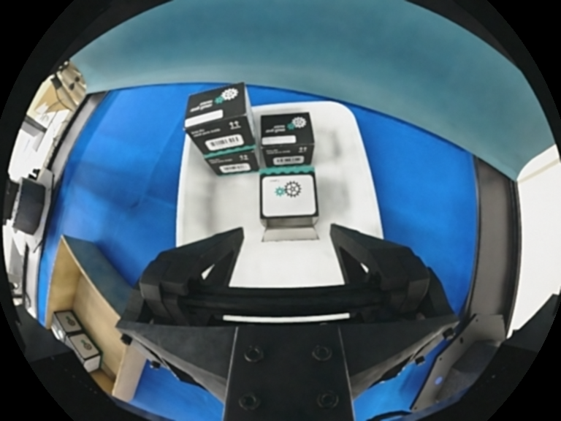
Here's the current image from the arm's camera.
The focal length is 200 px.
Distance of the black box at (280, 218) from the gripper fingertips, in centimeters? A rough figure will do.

4

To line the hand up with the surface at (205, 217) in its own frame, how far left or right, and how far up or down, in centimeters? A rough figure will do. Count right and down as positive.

[-10, 3]

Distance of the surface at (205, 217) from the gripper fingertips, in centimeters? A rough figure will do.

13

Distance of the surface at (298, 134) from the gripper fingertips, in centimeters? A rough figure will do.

11

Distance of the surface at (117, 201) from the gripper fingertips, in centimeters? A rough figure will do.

30

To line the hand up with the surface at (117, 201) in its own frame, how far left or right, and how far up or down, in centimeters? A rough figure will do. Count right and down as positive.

[-28, 2]

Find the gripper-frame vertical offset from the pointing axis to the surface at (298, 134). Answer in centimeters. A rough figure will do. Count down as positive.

-7

